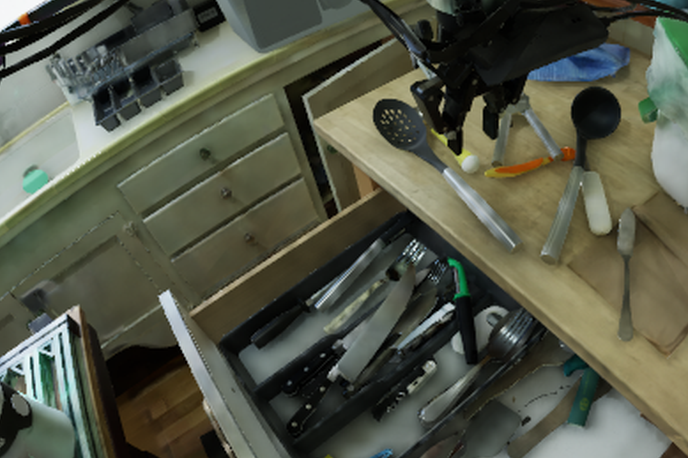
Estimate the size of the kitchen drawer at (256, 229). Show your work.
True span ≈ 45.4 cm
Opposite edges: (183, 277), (309, 196)
Span in the image = √((309 − 183)² + (277 − 196)²) = 150 px
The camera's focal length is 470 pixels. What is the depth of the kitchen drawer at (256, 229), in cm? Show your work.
Distance = focal length × true span ÷ span in the image = 470 × 45.4 ÷ 150 = 142.3 cm
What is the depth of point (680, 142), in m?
0.519
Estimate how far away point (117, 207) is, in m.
1.068
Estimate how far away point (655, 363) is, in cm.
44.2
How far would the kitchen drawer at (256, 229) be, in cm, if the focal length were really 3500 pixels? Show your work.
Distance = focal length × true span ÷ span in the image = 3500 × 45.4 ÷ 150 = 1059.3 cm
